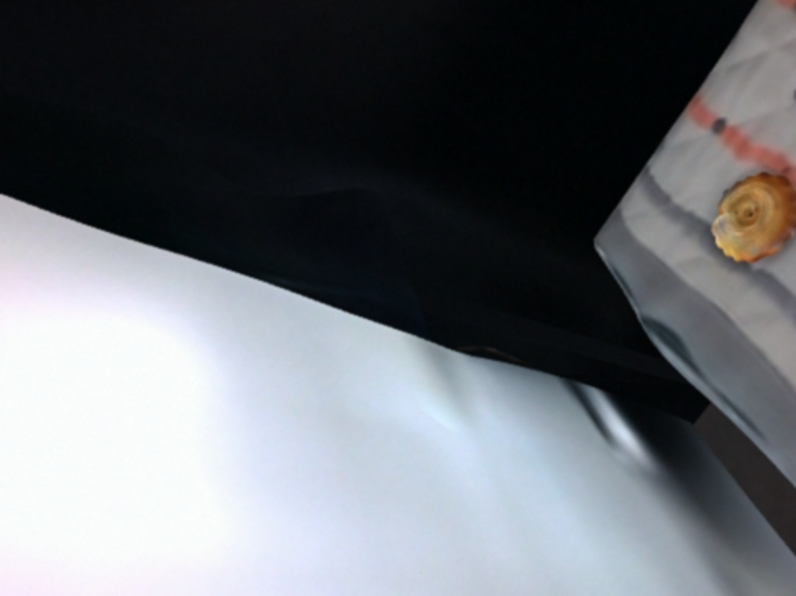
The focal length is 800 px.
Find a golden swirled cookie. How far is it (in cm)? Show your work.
Location: (769, 219)
Endpoints: (747, 261), (768, 173)
Apparent size = √((768 - 747)² + (261 - 173)²) = 90 px
True size ≈ 4.2 cm
Distance = focal length · true size / apparent size = 800 · 4.2 / 90 = 37.3 cm
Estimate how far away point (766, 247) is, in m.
0.36
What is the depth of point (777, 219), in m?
0.36
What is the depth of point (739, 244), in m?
0.37
